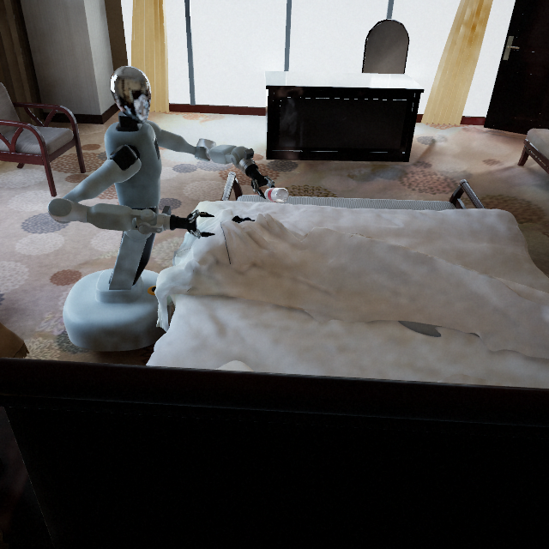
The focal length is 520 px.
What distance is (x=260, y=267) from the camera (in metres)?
2.294

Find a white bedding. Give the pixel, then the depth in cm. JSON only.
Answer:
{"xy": [440, 295], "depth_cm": 219.4}

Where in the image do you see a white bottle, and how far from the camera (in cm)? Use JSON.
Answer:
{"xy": [282, 193], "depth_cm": 222.4}

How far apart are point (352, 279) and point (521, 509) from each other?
1227 mm

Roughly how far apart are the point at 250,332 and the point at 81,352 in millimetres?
1224

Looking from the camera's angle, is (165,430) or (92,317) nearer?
(165,430)

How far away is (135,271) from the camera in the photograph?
2.704m

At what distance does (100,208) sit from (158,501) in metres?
1.326

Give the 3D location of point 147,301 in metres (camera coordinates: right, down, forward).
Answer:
(-0.687, 0.147, 2.807)

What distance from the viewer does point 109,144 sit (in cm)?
231.3

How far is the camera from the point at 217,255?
7.367ft

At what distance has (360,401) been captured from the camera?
1.017 meters

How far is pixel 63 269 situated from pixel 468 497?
121.22 inches

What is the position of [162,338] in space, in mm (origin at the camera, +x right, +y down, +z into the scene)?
(-464, 265, 2145)

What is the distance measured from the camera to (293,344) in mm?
2062

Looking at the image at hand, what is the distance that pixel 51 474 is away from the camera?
1.189 meters

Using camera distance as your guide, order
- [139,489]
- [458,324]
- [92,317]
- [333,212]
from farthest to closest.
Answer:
1. [333,212]
2. [92,317]
3. [458,324]
4. [139,489]

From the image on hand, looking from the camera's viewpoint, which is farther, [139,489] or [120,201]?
[120,201]

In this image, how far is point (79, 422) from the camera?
1094mm
